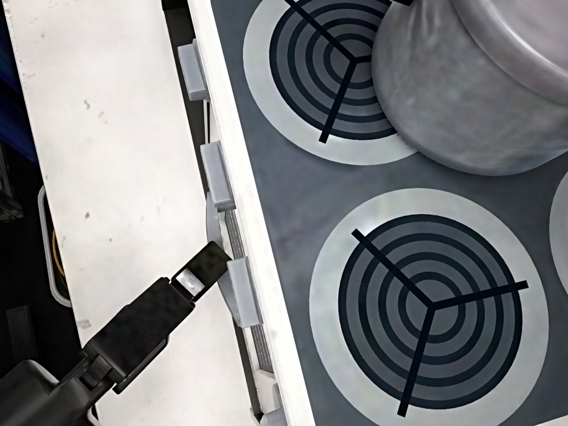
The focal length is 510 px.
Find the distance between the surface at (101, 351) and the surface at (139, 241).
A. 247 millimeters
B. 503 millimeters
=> B
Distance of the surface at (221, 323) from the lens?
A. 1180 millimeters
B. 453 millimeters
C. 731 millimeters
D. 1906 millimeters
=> C
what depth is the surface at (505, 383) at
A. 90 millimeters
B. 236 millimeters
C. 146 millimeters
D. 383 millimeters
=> B
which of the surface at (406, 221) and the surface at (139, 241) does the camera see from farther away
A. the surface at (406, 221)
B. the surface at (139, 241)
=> B
